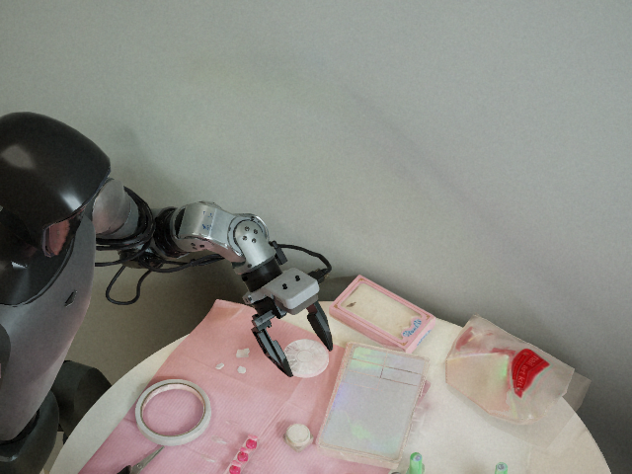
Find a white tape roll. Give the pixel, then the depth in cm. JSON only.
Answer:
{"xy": [207, 412], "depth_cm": 188.7}

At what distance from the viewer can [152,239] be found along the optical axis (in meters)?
1.898

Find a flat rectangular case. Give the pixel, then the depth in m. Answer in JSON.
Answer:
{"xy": [374, 434], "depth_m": 1.840}

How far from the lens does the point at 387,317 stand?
6.484 ft

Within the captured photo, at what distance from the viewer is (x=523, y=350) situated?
1.888m

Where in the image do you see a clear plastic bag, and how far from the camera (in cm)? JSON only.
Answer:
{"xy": [511, 365], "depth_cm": 187.3}

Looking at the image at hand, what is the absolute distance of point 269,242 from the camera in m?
1.905

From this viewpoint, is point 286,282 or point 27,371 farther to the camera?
point 286,282

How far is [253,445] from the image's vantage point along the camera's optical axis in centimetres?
185.1

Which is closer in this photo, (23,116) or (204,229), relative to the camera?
(23,116)

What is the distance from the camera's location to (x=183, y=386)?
1918mm

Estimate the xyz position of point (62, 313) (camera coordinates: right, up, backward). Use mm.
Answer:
(-285, -86, -1681)

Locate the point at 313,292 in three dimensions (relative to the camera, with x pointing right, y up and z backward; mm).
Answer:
(-3, -67, -1807)

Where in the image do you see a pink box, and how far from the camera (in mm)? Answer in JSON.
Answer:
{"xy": [374, 313], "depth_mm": 1981}

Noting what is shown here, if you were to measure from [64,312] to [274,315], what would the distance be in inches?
11.25

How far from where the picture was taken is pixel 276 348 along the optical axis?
1.855m

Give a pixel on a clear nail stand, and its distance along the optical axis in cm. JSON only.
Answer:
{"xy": [253, 440], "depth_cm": 184.8}

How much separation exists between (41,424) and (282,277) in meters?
0.384

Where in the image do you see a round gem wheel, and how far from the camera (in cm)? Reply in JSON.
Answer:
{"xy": [304, 362], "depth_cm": 188.4}

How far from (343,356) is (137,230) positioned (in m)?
0.311

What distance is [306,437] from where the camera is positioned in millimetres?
1854

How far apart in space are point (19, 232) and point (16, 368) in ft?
0.531

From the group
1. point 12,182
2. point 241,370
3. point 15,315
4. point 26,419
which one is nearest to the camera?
point 12,182
